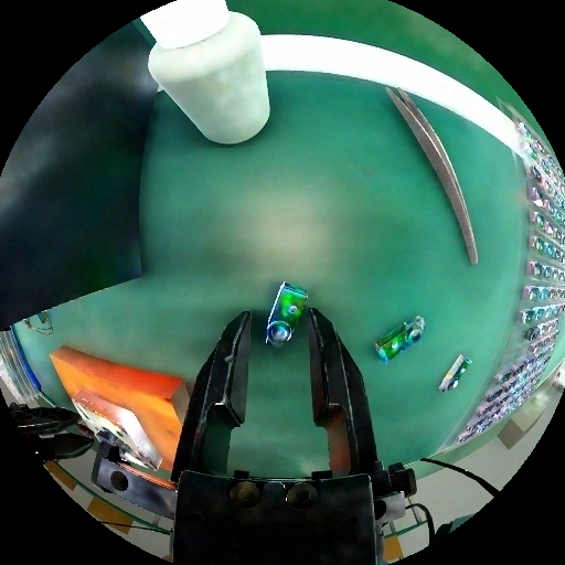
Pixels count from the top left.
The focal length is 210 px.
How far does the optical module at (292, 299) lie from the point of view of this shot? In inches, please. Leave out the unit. 3.7
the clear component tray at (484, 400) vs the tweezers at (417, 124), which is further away clear component tray
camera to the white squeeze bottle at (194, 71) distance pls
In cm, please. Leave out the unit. 3.0
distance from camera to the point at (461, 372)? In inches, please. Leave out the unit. 4.3
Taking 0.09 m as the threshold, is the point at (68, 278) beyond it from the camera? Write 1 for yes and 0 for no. 0
